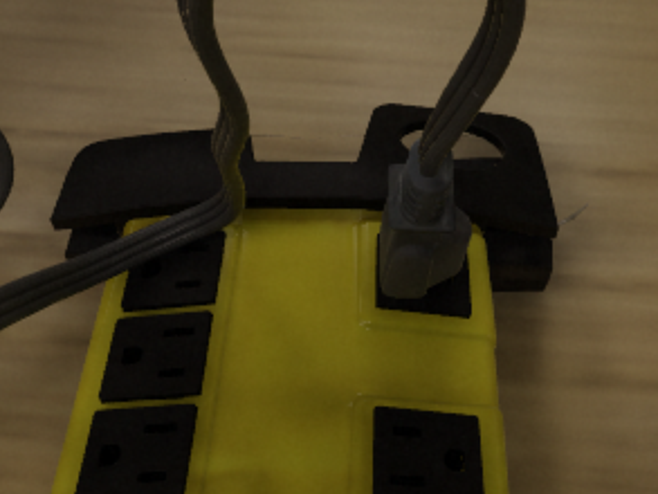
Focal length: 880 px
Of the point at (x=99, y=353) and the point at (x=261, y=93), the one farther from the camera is the point at (x=261, y=93).
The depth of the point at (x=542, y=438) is 11in.
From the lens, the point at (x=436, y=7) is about 16in away.
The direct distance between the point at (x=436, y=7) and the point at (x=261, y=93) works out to 4in.
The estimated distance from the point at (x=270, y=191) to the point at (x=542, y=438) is 4in.
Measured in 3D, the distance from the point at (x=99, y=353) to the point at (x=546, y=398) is 5in.
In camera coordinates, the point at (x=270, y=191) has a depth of 11in.
